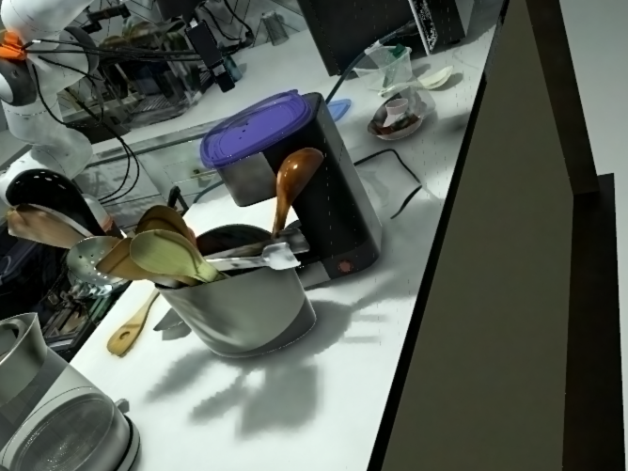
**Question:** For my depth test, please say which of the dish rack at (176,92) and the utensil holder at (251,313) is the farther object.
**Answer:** the dish rack

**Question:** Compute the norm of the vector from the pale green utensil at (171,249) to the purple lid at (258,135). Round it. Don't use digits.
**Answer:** twenty-three centimetres

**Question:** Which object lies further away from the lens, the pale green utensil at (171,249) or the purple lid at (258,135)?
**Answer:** the purple lid

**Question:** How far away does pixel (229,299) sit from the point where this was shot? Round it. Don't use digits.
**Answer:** eighty-five centimetres

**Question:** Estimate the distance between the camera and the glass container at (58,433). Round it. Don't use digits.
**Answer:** seventy-seven centimetres

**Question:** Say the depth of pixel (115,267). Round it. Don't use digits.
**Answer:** seventy-five centimetres

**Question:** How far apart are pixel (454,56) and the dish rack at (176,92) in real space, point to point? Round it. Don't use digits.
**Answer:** one hundred centimetres

